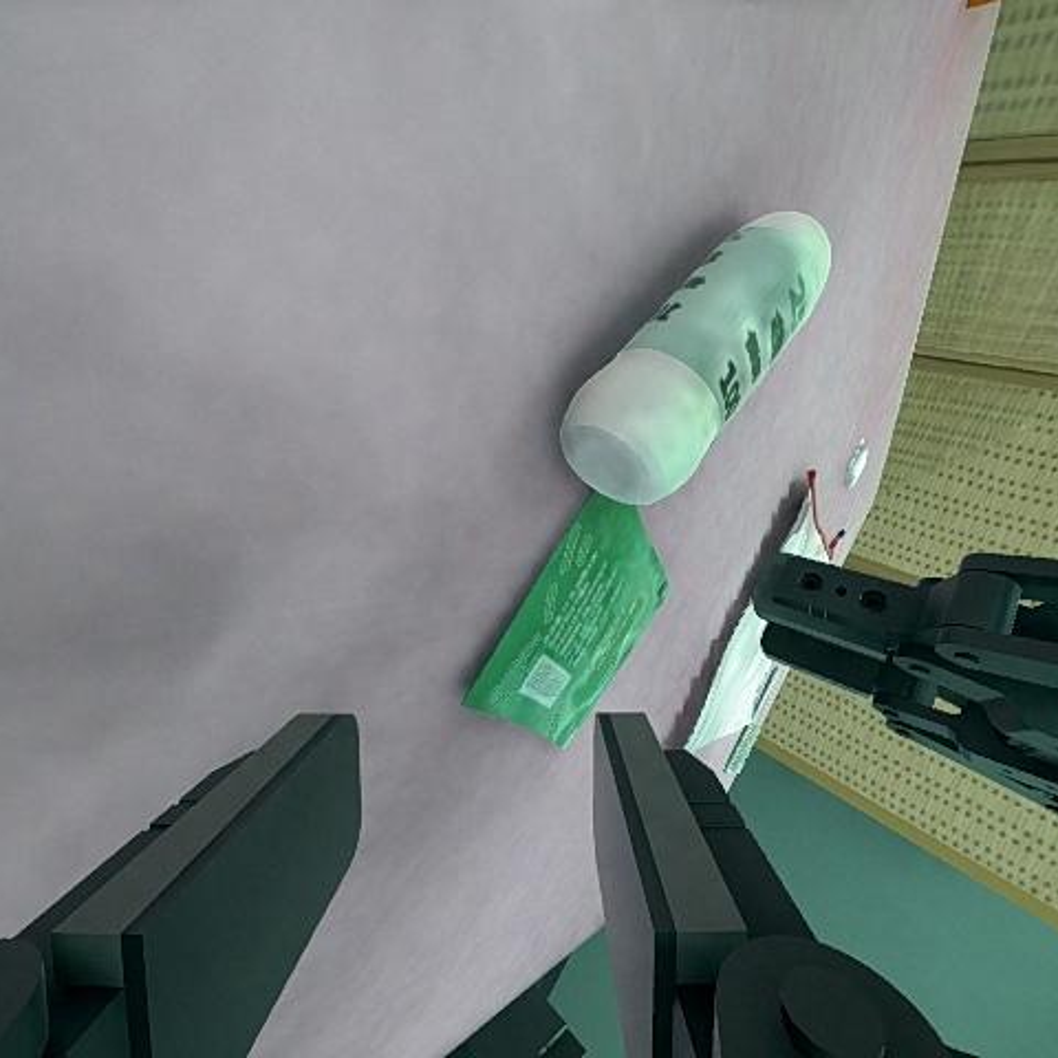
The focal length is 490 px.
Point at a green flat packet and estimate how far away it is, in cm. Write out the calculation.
Pixel: (611, 583)
Edge pixels: (518, 724), (641, 522)
Apparent size = sqrt((641 - 518)^2 + (724 - 522)^2) = 237 px
Actual size ≈ 8.6 cm
Depth = focal length * actual size / apparent size = 490 * 8.6 / 237 = 17.8 cm
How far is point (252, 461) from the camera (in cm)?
7.9
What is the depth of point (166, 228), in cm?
6.2
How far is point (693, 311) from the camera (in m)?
0.128
